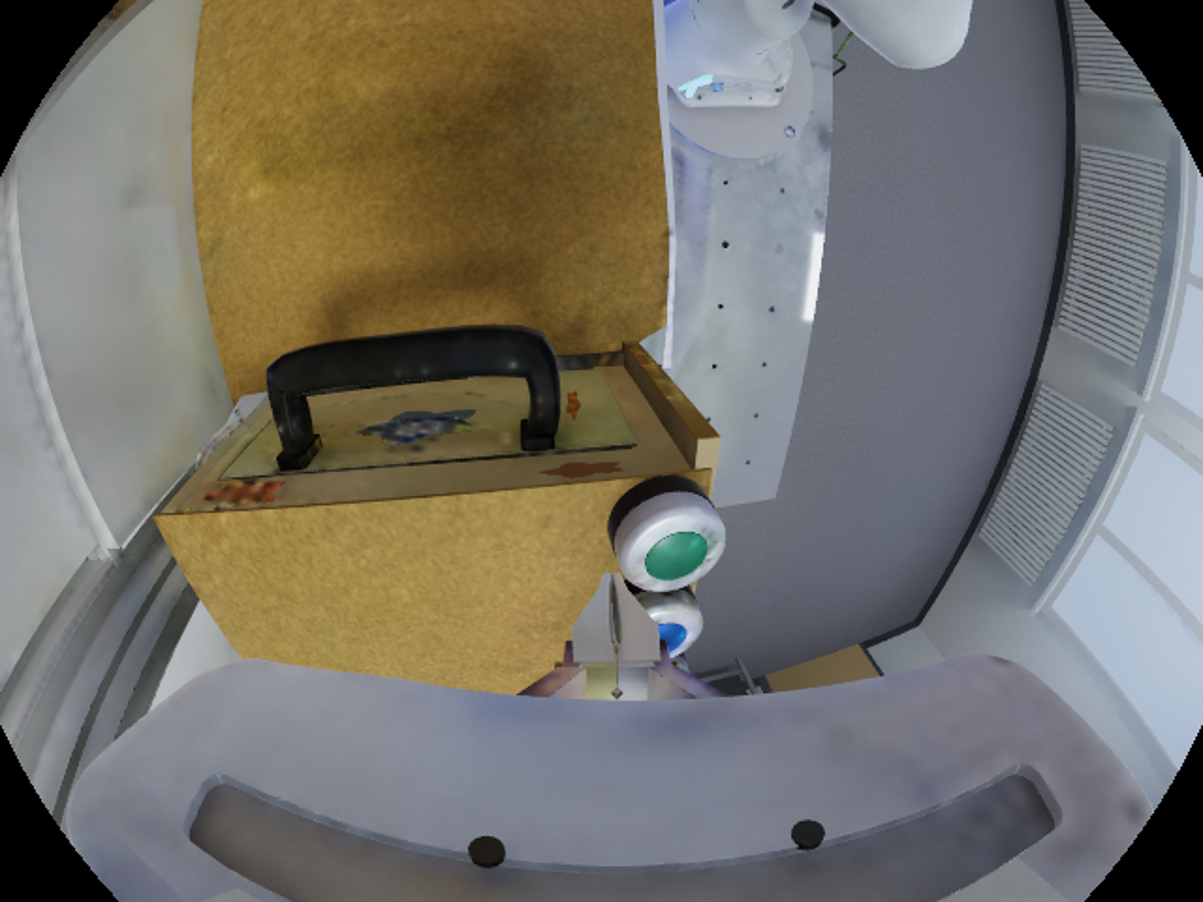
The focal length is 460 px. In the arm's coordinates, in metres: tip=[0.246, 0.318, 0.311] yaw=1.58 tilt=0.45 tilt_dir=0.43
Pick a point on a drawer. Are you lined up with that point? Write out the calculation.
Drawer: pixel (514, 403)
Spot straight below the gripper: (544, 351)
Error right in the image ≈ -0.034 m
Error up in the image ≈ -0.016 m
Image right, in the arm's axes = (cos(yaw), sin(yaw)) = (cos(1.58), sin(1.58)) = (-0.009, 1.000)
Image up, in the arm's axes = (-sin(yaw), cos(yaw)) = (-1.000, -0.009)
Move = error right × image right + error up × image up = -0.034 × (-0.009, 1.000) + (-0.016) × (-1.000, -0.009) = (0.016, -0.034) m
Target = tip + move = (0.246, 0.318) + (0.016, -0.034) = (0.262, 0.284) m
Distance to move = √(0.016² + (-0.034)²) = 0.038 m
Lined up (within 0.02 m)? 0.038 ≥ 0.02, so no
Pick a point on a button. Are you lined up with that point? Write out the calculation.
Button: pixel (640, 530)
Spot straight below the gripper: (544, 351)
Error right in the image ≈ 0.030 m
Error up in the image ≈ -0.025 m
Image right, in the arm's axes = (cos(yaw), sin(yaw)) = (cos(1.58), sin(1.58)) = (-0.009, 1.000)
Image up, in the arm's axes = (-sin(yaw), cos(yaw)) = (-1.000, -0.009)
Move = error right × image right + error up × image up = 0.030 × (-0.009, 1.000) + (-0.025) × (-1.000, -0.009) = (0.025, 0.030) m
Target = tip + move = (0.246, 0.318) + (0.025, 0.030) = (0.271, 0.348) m
Distance to move = √(0.025² + 0.030²) = 0.039 m
Lined up (within 0.02 m)? 0.039 ≥ 0.02, so no
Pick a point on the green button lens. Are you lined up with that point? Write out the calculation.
Green button lens: pixel (681, 545)
Spot straight below the gripper: (544, 351)
Error right in the image ≈ 0.055 m
Error up in the image ≈ -0.038 m
Image right, in the arm's axes = (cos(yaw), sin(yaw)) = (cos(1.58), sin(1.58)) = (-0.009, 1.000)
Image up, in the arm's axes = (-sin(yaw), cos(yaw)) = (-1.000, -0.009)
Move = error right × image right + error up × image up = 0.055 × (-0.009, 1.000) + (-0.038) × (-1.000, -0.009) = (0.038, 0.055) m
Target = tip + move = (0.246, 0.318) + (0.038, 0.055) = (0.284, 0.373) m
Distance to move = √(0.038² + 0.055²) = 0.067 m
Lined up (within 0.02 m)? 0.067 ≥ 0.02, so no
